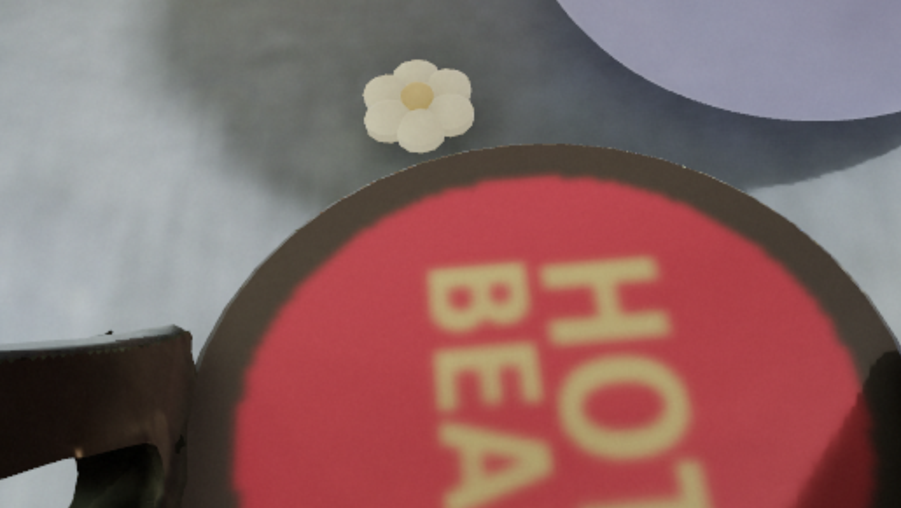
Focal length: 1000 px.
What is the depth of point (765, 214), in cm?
10.7
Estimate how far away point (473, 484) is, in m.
0.090
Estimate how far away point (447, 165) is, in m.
0.111
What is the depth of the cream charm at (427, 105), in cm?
17.8
